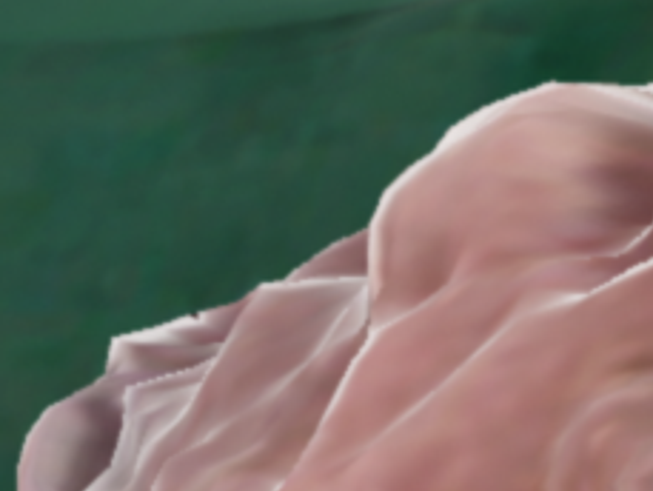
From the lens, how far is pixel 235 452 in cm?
39.3

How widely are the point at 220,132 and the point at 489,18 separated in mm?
32

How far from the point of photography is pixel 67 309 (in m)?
0.547

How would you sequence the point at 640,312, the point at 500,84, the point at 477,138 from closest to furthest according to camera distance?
the point at 640,312 < the point at 477,138 < the point at 500,84

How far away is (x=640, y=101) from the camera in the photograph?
39.8cm

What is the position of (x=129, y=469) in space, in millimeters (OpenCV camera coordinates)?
(-16, 18, 427)

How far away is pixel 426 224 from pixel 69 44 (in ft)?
0.578

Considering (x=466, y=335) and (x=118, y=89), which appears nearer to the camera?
(x=466, y=335)

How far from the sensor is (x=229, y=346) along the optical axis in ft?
1.340

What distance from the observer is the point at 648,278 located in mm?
351

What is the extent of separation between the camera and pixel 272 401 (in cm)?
39.5

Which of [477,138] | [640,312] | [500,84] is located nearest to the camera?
[640,312]

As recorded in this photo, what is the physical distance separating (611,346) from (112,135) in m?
0.202

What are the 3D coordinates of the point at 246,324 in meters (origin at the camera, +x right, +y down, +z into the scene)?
(-0.006, 0.006, 0.411)

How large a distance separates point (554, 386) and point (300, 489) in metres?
0.026

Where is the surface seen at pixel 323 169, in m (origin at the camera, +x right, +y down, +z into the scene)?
(0.000, -0.008, 0.532)

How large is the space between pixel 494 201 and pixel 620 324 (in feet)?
0.095

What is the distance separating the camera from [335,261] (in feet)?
1.398

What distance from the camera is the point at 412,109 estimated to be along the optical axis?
0.528 m

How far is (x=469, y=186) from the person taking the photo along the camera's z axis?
37.9cm

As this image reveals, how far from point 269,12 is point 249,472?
167 millimetres

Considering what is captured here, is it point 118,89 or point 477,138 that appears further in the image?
point 118,89

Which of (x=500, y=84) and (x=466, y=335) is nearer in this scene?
(x=466, y=335)
